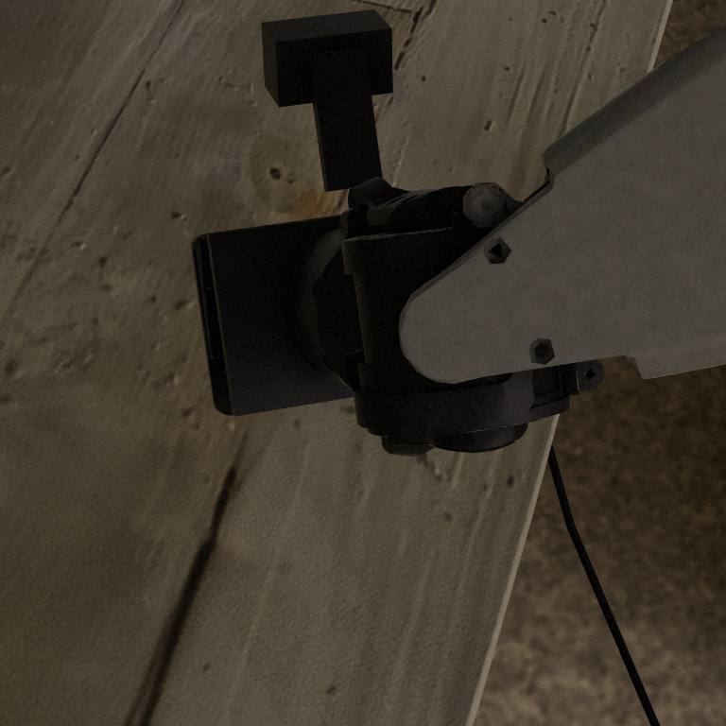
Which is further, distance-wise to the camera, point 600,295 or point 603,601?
point 603,601

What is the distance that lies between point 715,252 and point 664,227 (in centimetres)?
1.5

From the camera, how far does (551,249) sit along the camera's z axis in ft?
1.650

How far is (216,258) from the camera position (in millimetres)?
655

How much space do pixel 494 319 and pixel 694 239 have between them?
0.058 meters

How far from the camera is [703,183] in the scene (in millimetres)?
498

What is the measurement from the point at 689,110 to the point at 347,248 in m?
0.108

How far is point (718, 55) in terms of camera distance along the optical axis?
49.4cm

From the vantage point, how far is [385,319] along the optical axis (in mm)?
534

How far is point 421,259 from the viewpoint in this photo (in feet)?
1.714

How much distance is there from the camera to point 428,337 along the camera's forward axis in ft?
1.668

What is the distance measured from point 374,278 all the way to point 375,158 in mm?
126

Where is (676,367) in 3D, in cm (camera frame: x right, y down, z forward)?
(8.5, 0.1, 50.7)

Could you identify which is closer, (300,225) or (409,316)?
(409,316)

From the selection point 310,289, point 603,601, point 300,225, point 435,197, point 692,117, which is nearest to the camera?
point 692,117

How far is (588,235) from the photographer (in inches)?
19.76

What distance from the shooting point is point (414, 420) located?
1.730 feet

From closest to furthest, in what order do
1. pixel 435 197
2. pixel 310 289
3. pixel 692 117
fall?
1. pixel 692 117
2. pixel 435 197
3. pixel 310 289

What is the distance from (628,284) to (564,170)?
1.38 inches

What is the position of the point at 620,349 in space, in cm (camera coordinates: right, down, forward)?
(7.0, -0.4, 50.4)

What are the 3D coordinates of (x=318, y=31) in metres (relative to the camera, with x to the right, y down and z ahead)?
(-0.016, -0.116, 0.651)

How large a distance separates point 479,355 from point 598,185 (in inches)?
2.21

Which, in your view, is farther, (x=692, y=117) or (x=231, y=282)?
(x=231, y=282)
